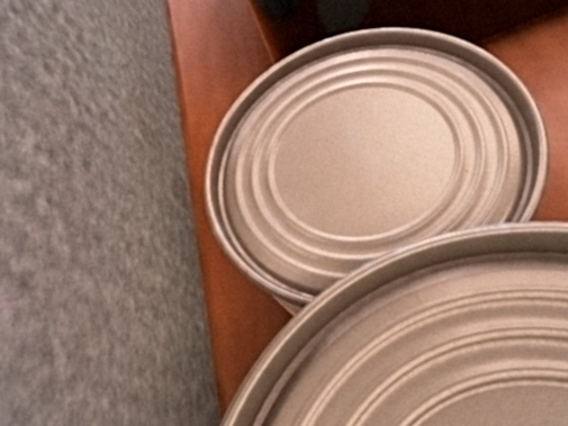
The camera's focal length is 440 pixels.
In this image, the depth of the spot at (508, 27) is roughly 157 millimetres.
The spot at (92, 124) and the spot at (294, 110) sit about 56 millimetres from each other.
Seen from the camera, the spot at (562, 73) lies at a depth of 147 millimetres.
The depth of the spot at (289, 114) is 103 millimetres.
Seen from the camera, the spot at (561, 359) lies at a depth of 42 millimetres.
